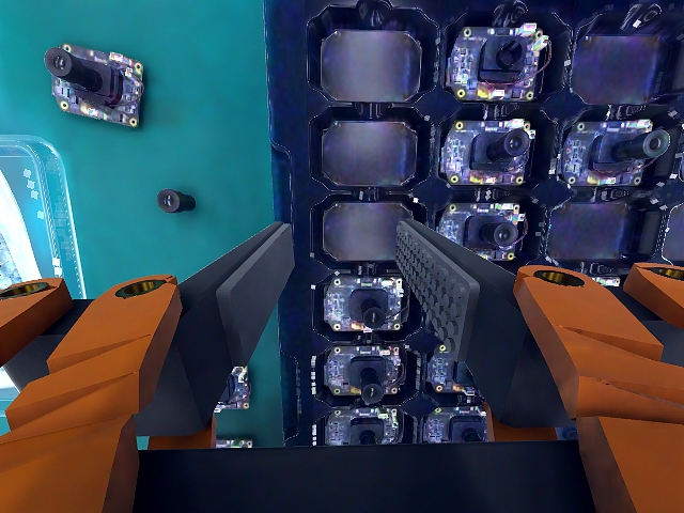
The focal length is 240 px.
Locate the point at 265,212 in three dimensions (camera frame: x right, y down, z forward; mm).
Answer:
(-54, -31, 167)

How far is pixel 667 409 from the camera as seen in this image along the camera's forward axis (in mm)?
18

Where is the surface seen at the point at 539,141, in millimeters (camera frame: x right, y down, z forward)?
(128, -75, 154)

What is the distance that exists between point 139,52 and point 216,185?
0.300 ft

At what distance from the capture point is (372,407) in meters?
0.181

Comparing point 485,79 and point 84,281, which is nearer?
point 485,79

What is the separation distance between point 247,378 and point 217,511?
0.192m

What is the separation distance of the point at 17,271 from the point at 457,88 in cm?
31.6

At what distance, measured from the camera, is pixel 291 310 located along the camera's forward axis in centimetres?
15.9

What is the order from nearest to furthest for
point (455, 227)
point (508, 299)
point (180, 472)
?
point (180, 472) < point (508, 299) < point (455, 227)

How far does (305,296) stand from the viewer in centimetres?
15.8

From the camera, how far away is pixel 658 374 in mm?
20

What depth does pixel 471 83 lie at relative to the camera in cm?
14.5

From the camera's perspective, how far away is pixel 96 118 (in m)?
0.152

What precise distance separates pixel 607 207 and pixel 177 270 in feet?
1.005

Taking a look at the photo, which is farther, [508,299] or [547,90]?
[547,90]

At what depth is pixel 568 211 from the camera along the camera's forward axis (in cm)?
16.4
